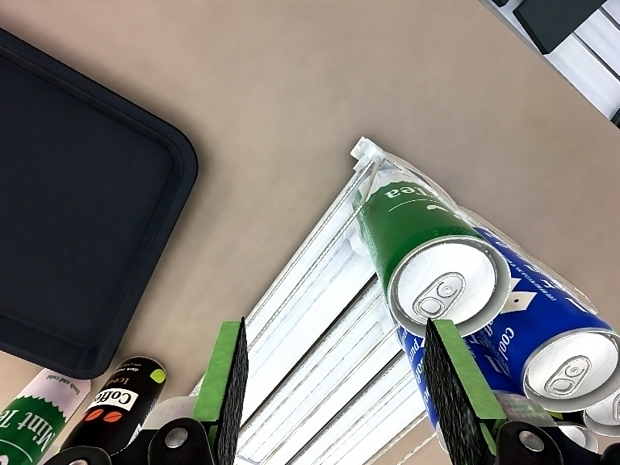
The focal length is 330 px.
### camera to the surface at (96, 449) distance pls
2.8 inches

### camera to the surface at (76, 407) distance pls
13.2 inches

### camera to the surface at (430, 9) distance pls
8.9 inches

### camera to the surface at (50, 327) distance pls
13.0 inches

